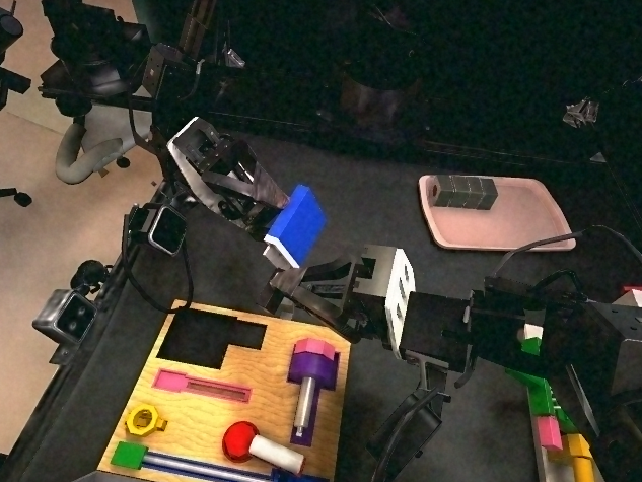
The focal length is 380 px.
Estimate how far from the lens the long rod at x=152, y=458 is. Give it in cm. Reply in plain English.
The long rod at x=152, y=458 is at a depth of 34.6 centimetres.

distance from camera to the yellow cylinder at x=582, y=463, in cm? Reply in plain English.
The yellow cylinder at x=582, y=463 sits 33.4 centimetres from the camera.

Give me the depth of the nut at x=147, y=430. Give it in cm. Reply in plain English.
The nut at x=147, y=430 appears at a camera distance of 34.9 centimetres.

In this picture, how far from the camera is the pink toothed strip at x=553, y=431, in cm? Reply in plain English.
Seen from the camera, the pink toothed strip at x=553, y=431 lies at a depth of 32.1 centimetres.

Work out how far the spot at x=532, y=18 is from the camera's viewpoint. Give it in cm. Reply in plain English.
From where the picture was taken, the spot at x=532, y=18 is about 65.6 centimetres away.

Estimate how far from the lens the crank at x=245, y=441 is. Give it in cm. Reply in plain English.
The crank at x=245, y=441 sits 34.6 centimetres from the camera.

